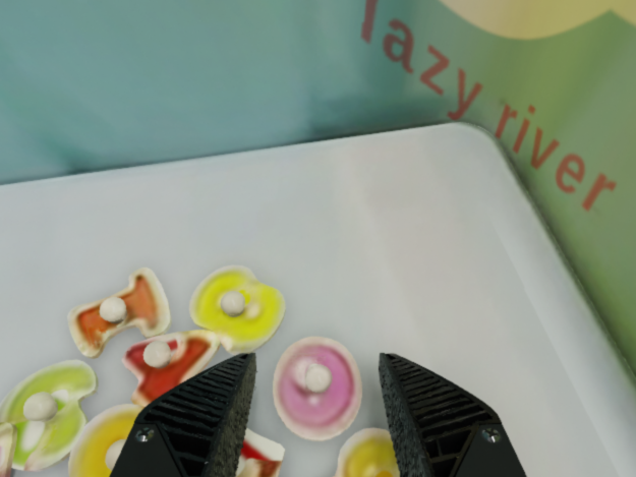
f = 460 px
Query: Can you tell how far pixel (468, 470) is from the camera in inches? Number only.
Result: 4.6
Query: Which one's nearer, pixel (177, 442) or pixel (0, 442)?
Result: pixel (177, 442)
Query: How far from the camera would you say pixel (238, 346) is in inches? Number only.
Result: 8.4
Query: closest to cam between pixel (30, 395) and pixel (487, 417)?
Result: pixel (487, 417)
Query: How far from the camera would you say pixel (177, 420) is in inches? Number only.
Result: 5.3
